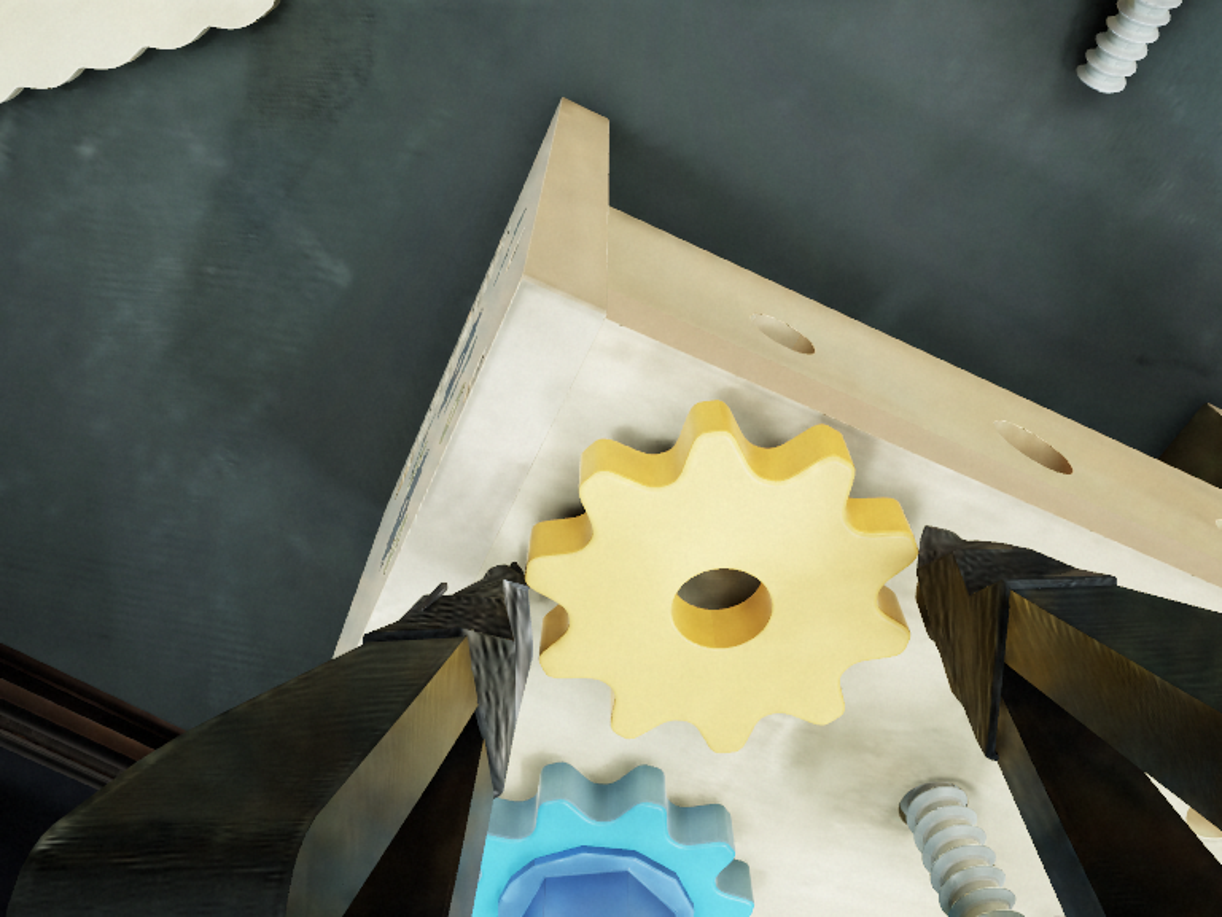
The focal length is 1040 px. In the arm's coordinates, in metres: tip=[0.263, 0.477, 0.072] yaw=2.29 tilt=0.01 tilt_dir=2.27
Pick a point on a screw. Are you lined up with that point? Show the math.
Screw: at (1098, 75)
Where the gripper would land: (712, 539)
Error right in the image ≈ 0.097 m
Error up in the image ≈ 0.037 m
Image right, in the arm's axes = (cos(yaw), sin(yaw)) = (cos(2.29), sin(2.29)) = (-0.659, 0.752)
Image up, in the arm's axes = (-sin(yaw), cos(yaw)) = (-0.752, -0.659)
Move = error right · image right + error up · image up = 0.097 · (-0.659, 0.752) + 0.037 · (-0.752, -0.659) = (-0.092, 0.049) m
Target = tip + move = (0.263, 0.477) + (-0.092, 0.049) = (0.171, 0.526) m
Length of the move = √((-0.092)² + 0.049²) = 0.104 m
Lined up (within 0.02 m)? 0.104 ≥ 0.02, so no
